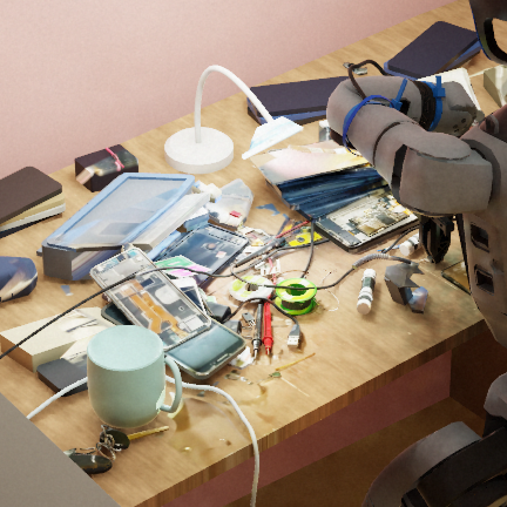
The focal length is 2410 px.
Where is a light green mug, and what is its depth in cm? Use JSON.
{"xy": [112, 357], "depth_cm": 270.9}
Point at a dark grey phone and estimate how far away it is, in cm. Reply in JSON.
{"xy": [200, 357], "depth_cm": 275.5}
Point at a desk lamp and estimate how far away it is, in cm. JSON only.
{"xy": [189, 146], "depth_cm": 313.2}
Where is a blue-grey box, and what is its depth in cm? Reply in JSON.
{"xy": [128, 218], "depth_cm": 293.8}
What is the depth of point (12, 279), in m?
2.86
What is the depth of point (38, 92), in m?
3.09
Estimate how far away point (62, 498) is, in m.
0.98
